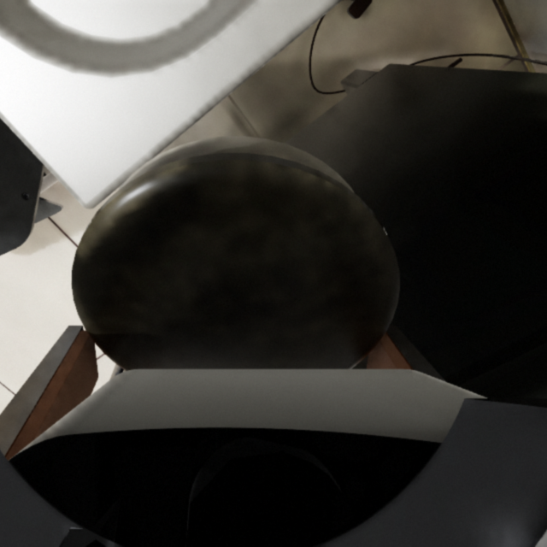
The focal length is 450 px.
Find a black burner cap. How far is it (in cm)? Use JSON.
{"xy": [268, 280], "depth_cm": 9.5}
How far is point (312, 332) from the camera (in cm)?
10.4
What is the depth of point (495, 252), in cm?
25.6
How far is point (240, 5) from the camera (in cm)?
17.0
